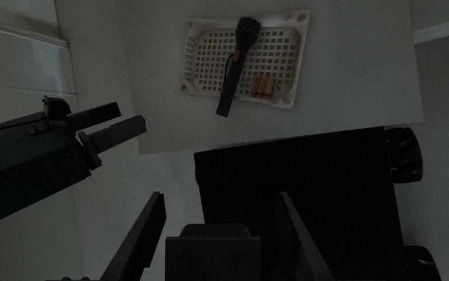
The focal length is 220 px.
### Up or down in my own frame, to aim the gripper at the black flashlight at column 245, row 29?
Move up.

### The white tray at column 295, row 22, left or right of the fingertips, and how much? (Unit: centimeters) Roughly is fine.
It comes to 14 cm to the right.

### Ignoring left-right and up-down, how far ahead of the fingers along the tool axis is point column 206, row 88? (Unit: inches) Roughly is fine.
About 17 in, forward only.

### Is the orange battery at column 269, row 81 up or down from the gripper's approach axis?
The gripper should go up.

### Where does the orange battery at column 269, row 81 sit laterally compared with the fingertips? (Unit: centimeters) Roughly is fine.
Should be 10 cm to the right.

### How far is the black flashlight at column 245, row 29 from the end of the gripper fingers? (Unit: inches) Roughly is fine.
That's about 15 in.

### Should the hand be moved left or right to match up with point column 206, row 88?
Left, as far as I can tell.

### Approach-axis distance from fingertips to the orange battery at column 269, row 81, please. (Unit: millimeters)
About 340 mm, forward only.

